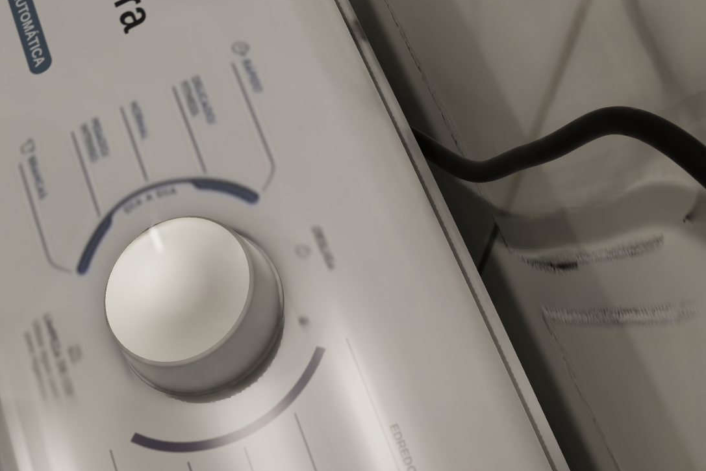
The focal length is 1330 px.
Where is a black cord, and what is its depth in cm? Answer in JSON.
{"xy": [635, 125], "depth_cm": 38.3}
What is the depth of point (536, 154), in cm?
45.1
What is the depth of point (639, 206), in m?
0.446
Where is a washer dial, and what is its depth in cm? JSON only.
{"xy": [188, 325], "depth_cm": 43.3}
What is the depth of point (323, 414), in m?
0.430
